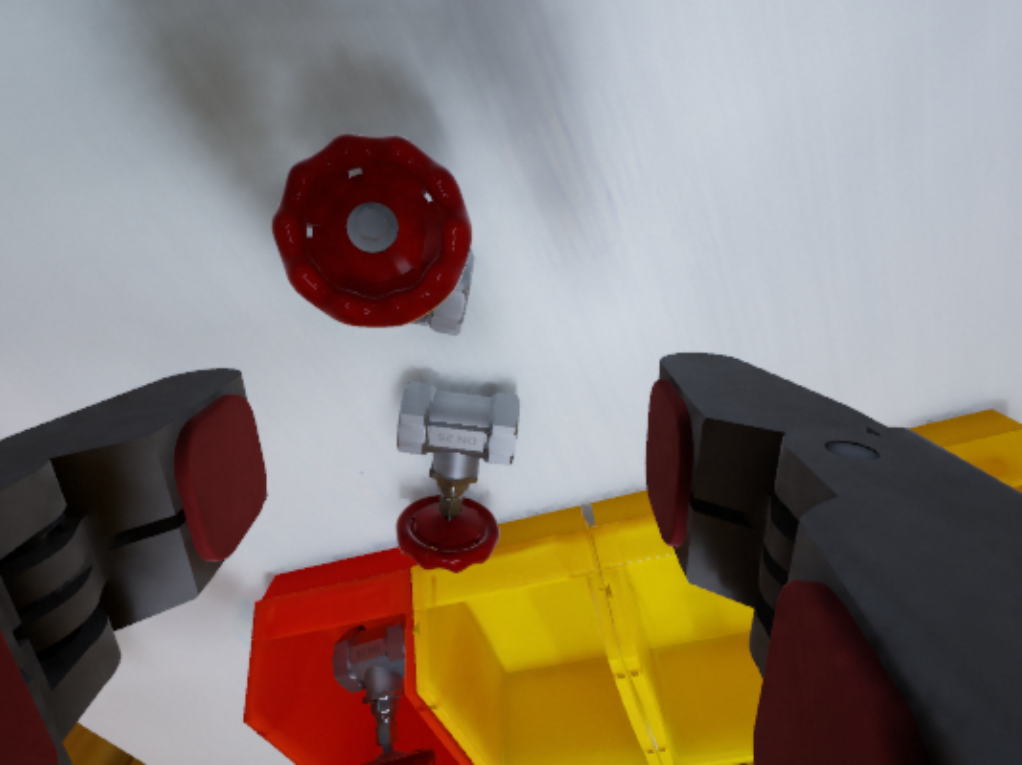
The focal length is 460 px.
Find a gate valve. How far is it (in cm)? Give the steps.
Location: (359, 221)
Edges: (272, 222), (471, 239)
Size in the image = √((471 − 272)² + (239 − 222)²) = 200 px
Actual size ≈ 6.1 cm
Distance = focal length × actual size ÷ size in the image = 460 × 6.1 ÷ 200 = 14.0 cm
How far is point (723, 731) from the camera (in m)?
0.313
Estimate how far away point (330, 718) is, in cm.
35.3
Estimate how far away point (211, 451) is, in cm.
9.2
